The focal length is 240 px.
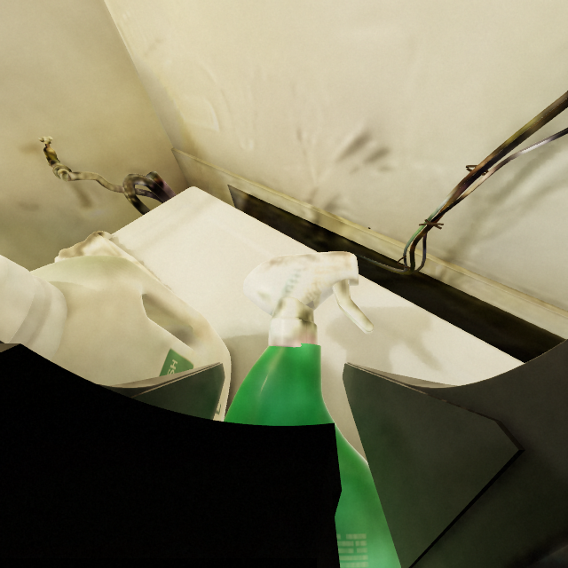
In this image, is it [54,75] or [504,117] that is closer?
[504,117]

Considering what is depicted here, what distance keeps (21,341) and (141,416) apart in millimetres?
94

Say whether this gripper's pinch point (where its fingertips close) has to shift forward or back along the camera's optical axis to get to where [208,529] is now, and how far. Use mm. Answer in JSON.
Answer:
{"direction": "back", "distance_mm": 103}

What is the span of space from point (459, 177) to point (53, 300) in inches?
13.15

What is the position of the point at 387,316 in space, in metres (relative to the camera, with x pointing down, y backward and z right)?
(0.033, -0.245, 0.107)

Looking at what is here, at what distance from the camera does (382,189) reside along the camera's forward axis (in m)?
0.318

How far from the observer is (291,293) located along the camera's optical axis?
0.157m

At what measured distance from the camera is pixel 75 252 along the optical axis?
0.351 meters

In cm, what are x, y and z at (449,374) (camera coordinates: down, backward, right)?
(7.9, -20.7, 14.4)

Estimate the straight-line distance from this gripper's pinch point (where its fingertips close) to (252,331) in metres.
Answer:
0.138

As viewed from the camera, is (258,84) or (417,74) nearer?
(417,74)

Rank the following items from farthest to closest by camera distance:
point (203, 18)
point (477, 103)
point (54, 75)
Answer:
point (54, 75)
point (203, 18)
point (477, 103)

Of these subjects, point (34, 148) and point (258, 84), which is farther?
point (34, 148)

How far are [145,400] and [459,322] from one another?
0.427 m

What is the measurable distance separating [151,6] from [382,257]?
0.560 metres

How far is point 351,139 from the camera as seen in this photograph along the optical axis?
303 millimetres

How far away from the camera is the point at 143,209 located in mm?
620

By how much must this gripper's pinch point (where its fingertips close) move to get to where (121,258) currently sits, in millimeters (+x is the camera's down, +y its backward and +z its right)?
(-61, -14, -97)

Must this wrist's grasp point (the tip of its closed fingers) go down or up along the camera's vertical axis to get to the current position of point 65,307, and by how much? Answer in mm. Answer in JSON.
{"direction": "up", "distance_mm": 37}

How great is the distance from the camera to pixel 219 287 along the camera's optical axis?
30.6cm

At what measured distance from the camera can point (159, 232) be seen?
0.399 metres

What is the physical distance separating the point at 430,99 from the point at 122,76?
0.660m

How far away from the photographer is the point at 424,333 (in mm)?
229

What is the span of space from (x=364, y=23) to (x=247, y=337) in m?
0.324

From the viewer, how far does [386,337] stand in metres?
0.235

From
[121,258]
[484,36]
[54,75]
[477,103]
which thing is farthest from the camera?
[54,75]

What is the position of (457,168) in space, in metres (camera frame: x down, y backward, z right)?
(-0.119, -0.245, 0.178)
